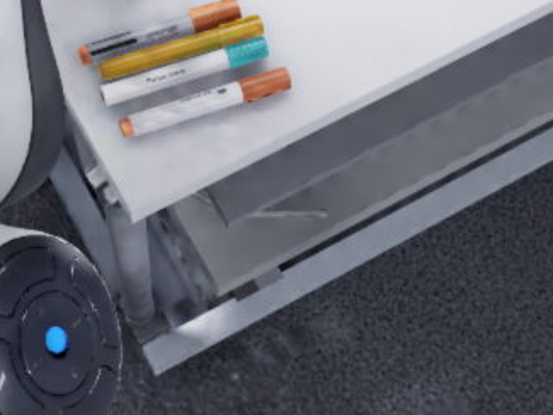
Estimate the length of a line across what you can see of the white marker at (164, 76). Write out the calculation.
Actual span ~ 10.6 cm
Opposite edges: (102, 96), (227, 57)
Span in the image = sqrt((227 - 102)**2 + (96 - 57)**2) = 131 px
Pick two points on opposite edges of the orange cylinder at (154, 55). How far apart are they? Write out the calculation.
Actual span ~ 10.2 cm
Opposite edges: (98, 72), (219, 37)
Span in the image = sqrt((219 - 98)**2 + (72 - 37)**2) = 126 px
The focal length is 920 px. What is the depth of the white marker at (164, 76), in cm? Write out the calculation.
Distance from the camera = focal length * actual span / span in the image = 920 * 10.6 / 131 = 74.4 cm
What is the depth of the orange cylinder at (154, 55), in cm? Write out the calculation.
Distance from the camera = focal length * actual span / span in the image = 920 * 10.2 / 126 = 74.5 cm
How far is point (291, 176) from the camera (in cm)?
92.5
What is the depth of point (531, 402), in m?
1.402
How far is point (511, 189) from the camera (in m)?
1.534
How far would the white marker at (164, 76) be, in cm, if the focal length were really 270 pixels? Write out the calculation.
Distance from the camera = focal length * actual span / span in the image = 270 * 10.6 / 131 = 21.8 cm
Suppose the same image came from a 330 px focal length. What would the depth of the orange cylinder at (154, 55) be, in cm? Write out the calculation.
Distance from the camera = focal length * actual span / span in the image = 330 * 10.2 / 126 = 26.7 cm
